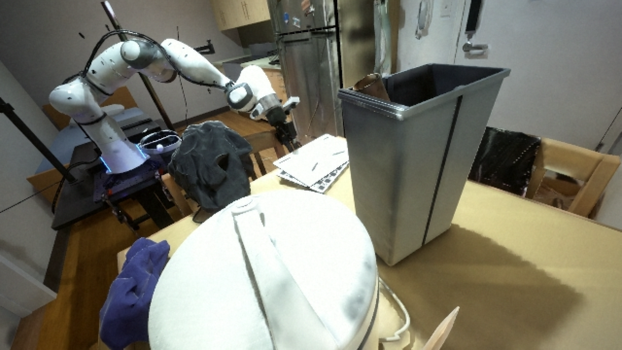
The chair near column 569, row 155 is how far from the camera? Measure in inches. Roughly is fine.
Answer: Around 23 inches
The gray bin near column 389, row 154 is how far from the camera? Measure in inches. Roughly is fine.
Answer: Around 13 inches
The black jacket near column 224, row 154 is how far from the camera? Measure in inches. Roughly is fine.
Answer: Around 30 inches
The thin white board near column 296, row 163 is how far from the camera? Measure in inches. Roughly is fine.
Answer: Around 33 inches
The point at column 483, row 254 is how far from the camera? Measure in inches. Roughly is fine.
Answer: Around 19 inches
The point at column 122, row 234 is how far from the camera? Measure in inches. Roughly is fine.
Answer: Around 75 inches
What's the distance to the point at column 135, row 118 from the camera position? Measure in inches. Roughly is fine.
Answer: Around 64 inches
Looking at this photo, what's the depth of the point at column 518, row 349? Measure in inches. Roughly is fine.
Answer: Around 14 inches
